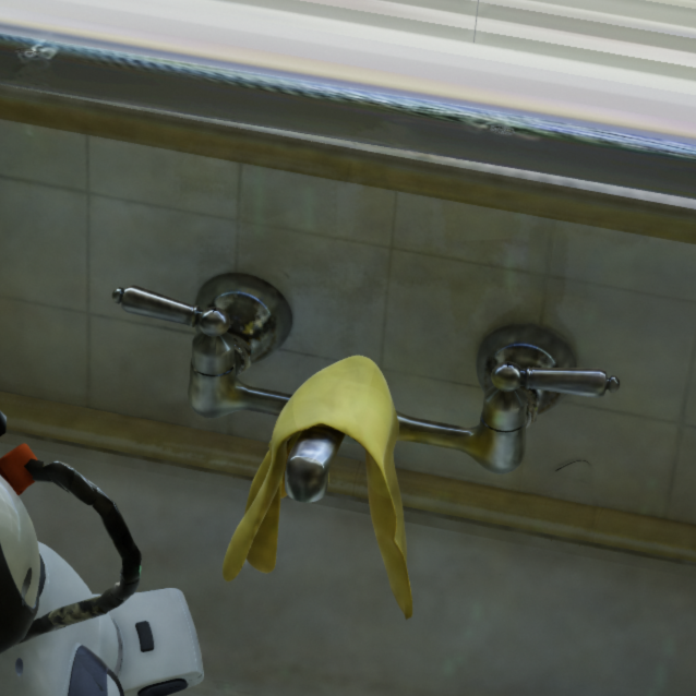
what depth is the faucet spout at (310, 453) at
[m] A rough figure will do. 1.7 m
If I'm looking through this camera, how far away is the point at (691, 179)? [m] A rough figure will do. 1.8 m
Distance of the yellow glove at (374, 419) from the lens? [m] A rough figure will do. 1.8 m
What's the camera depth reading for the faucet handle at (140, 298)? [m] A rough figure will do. 1.8 m
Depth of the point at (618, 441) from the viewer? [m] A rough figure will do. 1.9 m
